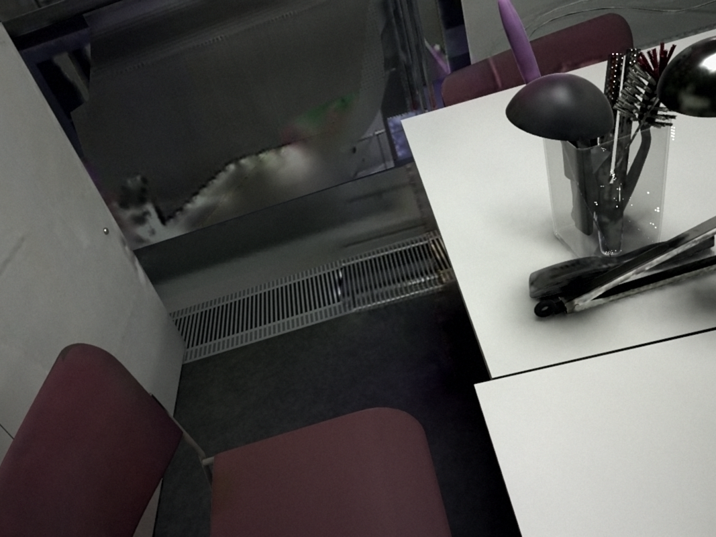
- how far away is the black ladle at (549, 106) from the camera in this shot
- 48.5 cm.
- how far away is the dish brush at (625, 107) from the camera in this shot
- 57.7 cm.
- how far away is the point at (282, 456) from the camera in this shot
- 93.5 cm.
